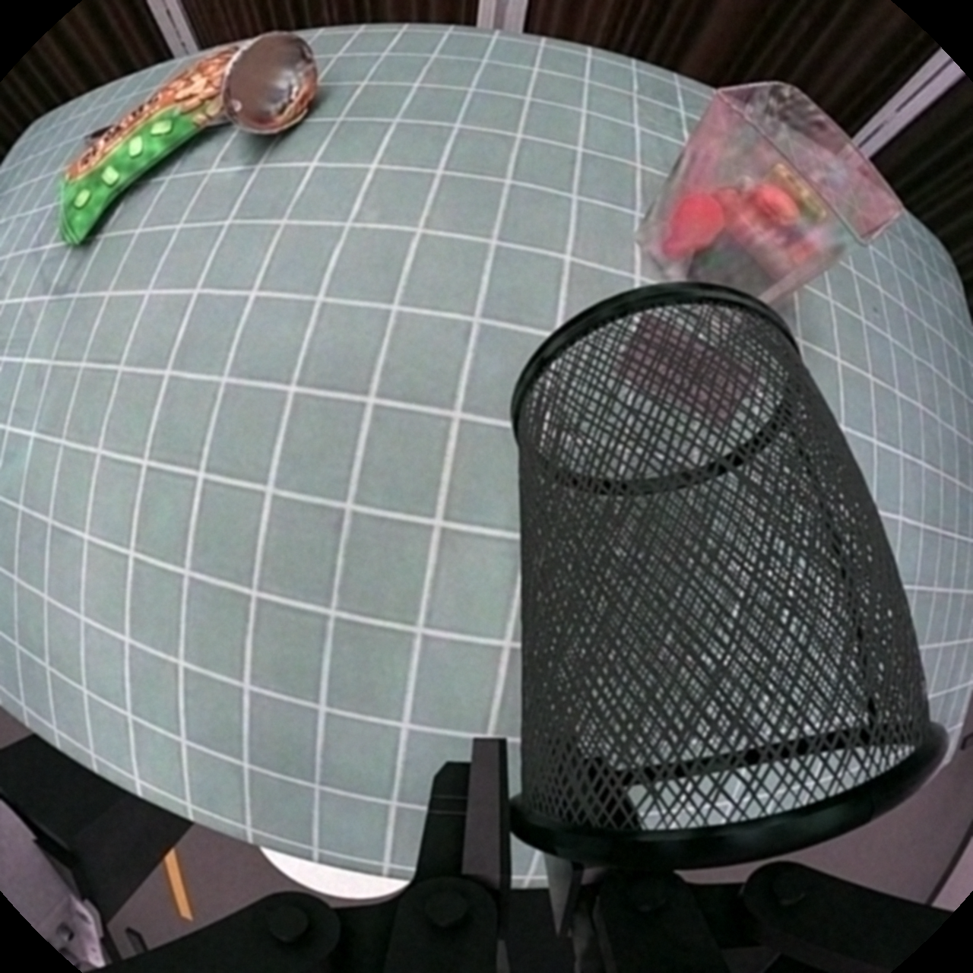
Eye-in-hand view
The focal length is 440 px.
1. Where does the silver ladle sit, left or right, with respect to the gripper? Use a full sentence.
Relative to the end effector, the silver ladle falls on the left.
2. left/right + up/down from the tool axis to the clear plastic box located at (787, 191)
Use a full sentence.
In the wrist camera view, aligning the jaws with the clear plastic box takes a move of 10.6 cm to the right and 16.8 cm up.
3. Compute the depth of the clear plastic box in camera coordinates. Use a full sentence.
In camera coordinates, the clear plastic box has a depth of 11.0 cm.
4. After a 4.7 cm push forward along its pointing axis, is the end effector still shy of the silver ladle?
yes
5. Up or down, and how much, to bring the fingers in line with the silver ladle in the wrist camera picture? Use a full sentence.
In the end effector's frame, the silver ladle's up/down displacement from the approach line is 32.6 cm up.
